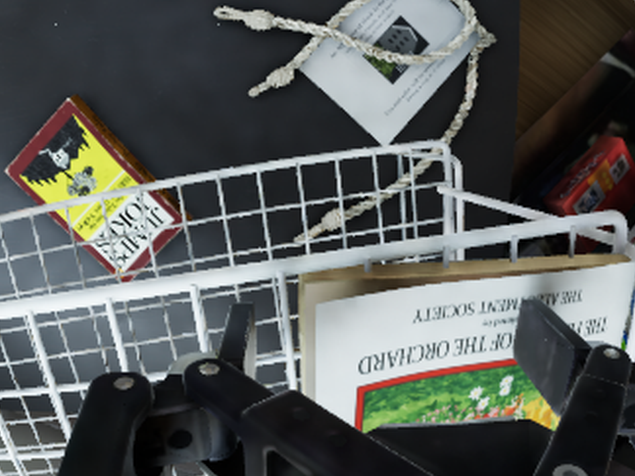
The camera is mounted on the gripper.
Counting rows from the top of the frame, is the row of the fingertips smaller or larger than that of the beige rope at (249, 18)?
larger
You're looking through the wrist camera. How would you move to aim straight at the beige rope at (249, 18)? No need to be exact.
left: 7 cm and up: 15 cm
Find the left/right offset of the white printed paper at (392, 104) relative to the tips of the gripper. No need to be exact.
right: 8 cm
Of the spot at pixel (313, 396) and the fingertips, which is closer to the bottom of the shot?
the spot at pixel (313, 396)
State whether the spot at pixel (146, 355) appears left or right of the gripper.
left
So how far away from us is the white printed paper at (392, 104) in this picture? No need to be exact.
51 cm
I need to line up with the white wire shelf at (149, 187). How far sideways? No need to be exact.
left: 12 cm
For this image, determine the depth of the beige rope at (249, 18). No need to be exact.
46 cm
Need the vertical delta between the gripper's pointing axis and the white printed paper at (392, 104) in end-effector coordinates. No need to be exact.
up: 7 cm
